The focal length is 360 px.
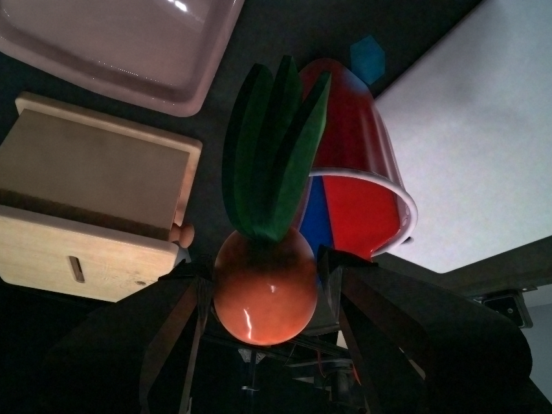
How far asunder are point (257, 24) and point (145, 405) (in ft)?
0.722

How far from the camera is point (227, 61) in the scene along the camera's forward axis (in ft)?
0.820

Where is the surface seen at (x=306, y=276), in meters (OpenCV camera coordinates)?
(0.010, 0.023, 0.121)

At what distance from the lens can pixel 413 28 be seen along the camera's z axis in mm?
224

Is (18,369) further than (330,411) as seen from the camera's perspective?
No

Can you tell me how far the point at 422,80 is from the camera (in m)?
0.247

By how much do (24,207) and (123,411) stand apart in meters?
0.232

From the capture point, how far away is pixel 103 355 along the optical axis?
0.224ft

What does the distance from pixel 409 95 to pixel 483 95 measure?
0.159ft

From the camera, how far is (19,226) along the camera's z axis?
0.774 feet

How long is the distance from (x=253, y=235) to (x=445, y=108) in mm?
211

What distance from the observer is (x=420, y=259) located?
46.3 cm

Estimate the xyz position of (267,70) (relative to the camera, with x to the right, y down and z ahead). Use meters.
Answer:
(-0.002, -0.036, 0.095)

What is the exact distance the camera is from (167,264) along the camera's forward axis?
271 millimetres

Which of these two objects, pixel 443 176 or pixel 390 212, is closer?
pixel 390 212

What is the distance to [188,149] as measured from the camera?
30.9cm

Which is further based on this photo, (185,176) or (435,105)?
(185,176)
